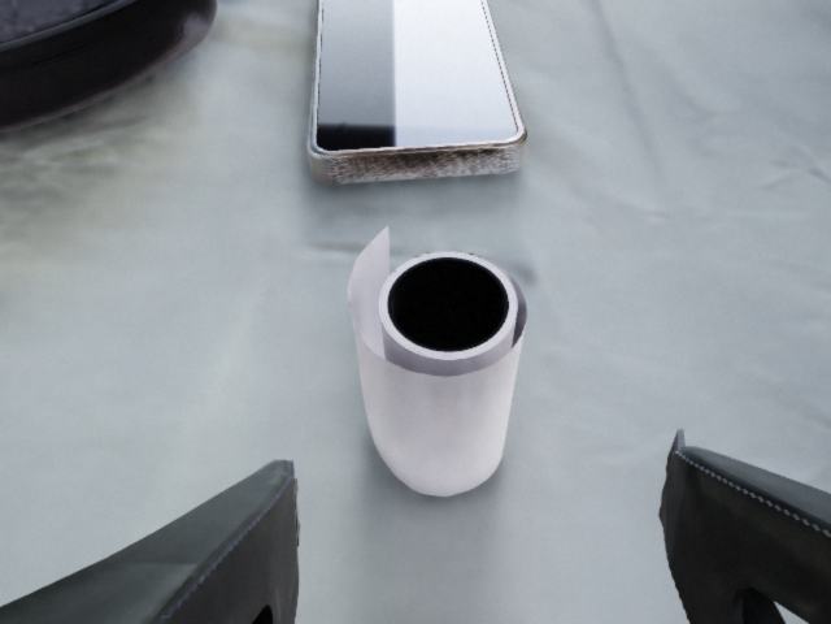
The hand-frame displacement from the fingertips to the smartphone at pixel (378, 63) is 2.5 cm to the left, 5.9 cm up and 20.9 cm forward.
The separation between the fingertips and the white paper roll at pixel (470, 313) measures 6.3 cm.
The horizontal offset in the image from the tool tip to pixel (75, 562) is 9.2 cm to the left.
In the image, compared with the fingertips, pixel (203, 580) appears lower.
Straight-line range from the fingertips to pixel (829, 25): 32.4 cm.
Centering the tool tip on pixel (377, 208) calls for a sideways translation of 2.3 cm to the left.
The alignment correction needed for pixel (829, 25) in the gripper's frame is 18.7 cm to the right and 7.6 cm up.
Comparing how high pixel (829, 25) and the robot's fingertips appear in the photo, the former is higher.
